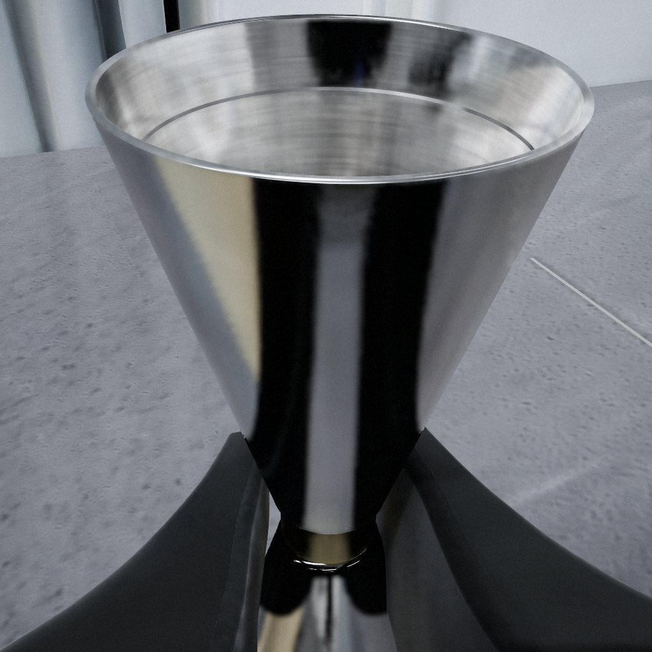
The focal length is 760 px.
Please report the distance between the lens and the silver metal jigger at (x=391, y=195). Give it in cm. About 5.5 cm from the camera.
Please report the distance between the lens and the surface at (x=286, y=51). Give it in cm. About 9.2 cm from the camera.
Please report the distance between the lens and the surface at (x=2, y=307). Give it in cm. About 36.6 cm from the camera.
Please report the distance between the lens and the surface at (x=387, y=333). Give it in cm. About 6.8 cm from the camera.
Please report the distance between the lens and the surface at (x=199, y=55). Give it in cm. About 8.7 cm from the camera.
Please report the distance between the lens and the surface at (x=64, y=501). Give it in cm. About 26.4 cm from the camera.
